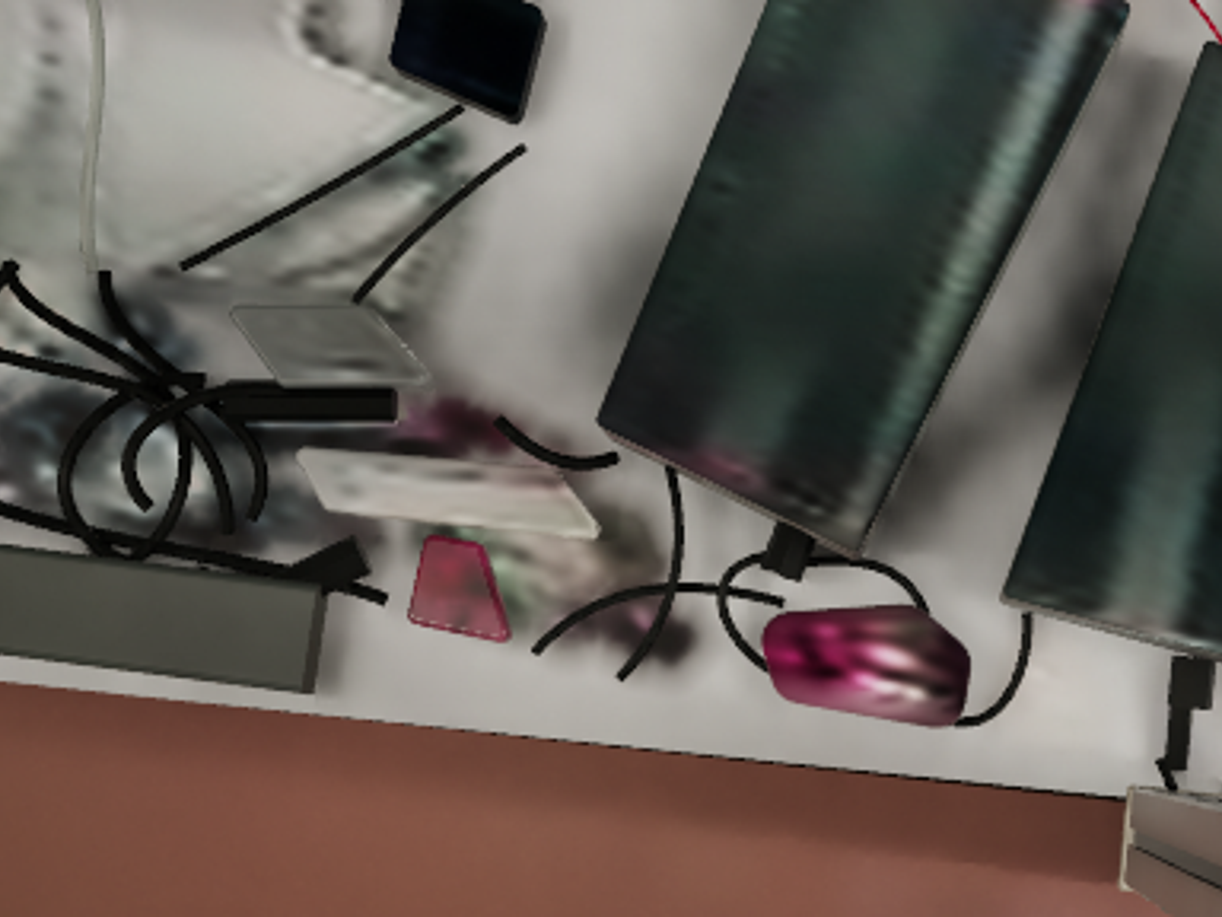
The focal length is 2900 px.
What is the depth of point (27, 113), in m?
1.230
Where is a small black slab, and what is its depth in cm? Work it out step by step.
Position in the image: (453, 33)
Opposite edges: (394, 31), (537, 67)
Apparent size = √((537 − 394)² + (67 − 31)²) = 147 px
Actual size ≈ 6.1 cm
Distance = focal length × actual size ÷ apparent size = 2900 × 6.1 ÷ 147 = 120.3 cm
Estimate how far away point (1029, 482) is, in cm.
119.9
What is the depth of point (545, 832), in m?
1.186
